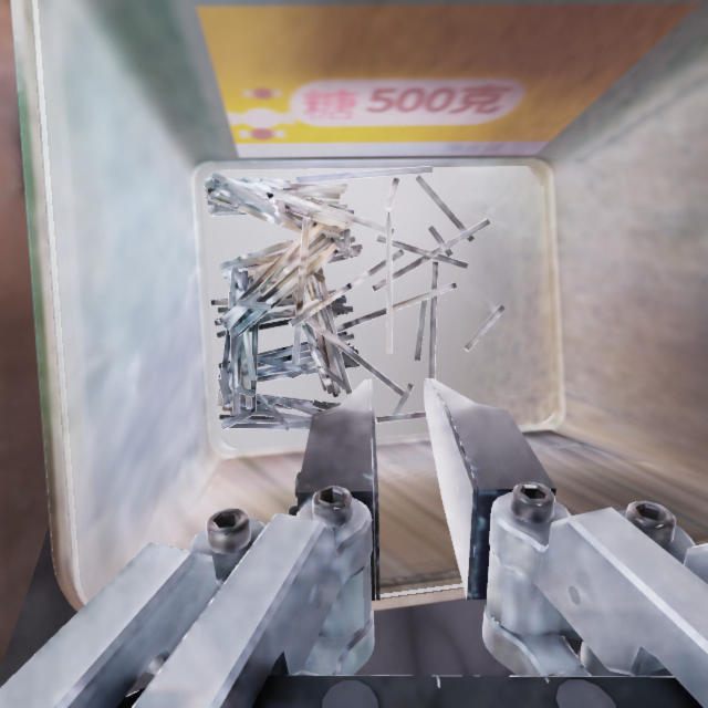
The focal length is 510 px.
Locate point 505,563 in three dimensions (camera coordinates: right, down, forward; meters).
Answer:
(0.020, 0.027, 0.066)

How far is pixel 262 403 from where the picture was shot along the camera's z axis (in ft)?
0.72

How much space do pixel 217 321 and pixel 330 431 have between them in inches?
5.51

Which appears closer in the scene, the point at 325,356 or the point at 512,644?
the point at 512,644

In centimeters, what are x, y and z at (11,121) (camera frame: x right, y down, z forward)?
(-9.1, -6.2, 13.5)

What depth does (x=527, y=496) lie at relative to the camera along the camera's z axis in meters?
0.07

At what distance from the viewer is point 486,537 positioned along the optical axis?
0.08m

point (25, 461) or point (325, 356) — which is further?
point (325, 356)

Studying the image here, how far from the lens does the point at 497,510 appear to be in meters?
0.07

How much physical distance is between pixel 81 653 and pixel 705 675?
0.160 feet

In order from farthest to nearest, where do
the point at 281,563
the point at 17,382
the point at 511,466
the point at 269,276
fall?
the point at 269,276
the point at 17,382
the point at 511,466
the point at 281,563

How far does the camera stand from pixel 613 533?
0.05 metres

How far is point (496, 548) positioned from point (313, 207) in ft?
0.57

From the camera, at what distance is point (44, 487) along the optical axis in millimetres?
151

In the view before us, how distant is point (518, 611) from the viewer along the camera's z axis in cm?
6.6

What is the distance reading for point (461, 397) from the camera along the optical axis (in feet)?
0.35

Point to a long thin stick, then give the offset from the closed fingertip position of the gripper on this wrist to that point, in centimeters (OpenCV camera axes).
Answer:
(297,320), offset (-3.5, -2.3, 7.7)

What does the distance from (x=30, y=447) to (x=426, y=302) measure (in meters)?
0.16
